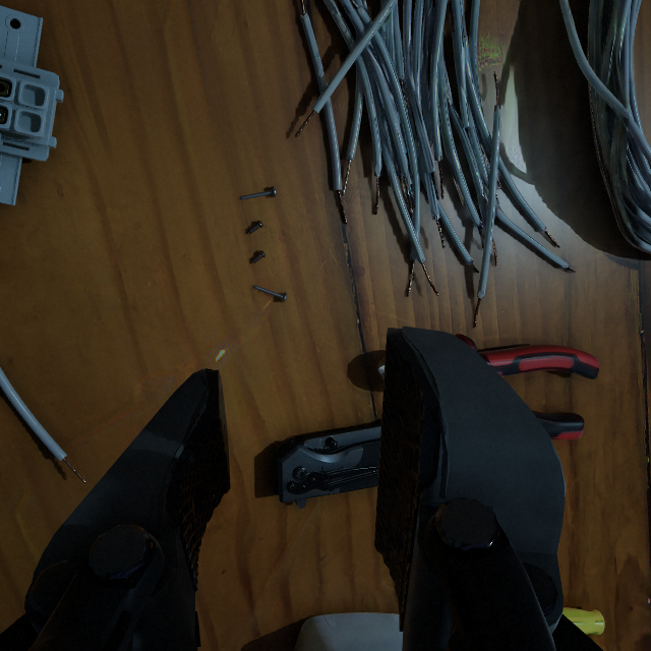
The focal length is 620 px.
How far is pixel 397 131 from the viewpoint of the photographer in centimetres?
32.1

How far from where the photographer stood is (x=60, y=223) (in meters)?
0.284

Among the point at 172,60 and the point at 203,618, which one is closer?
the point at 172,60

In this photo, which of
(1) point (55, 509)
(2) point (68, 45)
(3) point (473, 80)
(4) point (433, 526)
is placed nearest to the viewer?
(4) point (433, 526)

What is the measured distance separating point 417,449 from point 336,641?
298 millimetres

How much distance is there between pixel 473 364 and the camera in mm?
94

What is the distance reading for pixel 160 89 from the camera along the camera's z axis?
0.289 metres

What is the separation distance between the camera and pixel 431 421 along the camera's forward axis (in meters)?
0.087

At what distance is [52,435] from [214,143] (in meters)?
0.160

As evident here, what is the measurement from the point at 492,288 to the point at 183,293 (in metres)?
0.184

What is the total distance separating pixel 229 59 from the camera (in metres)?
0.298

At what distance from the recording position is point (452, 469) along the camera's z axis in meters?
0.085

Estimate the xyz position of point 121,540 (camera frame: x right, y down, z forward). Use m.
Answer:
(-0.027, 0.028, 0.082)

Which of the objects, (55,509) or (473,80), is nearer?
(55,509)

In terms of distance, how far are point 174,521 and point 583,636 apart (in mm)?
61

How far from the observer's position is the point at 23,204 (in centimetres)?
27.7

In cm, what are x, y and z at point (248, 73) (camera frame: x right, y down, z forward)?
(-3.7, -12.2, 30.2)
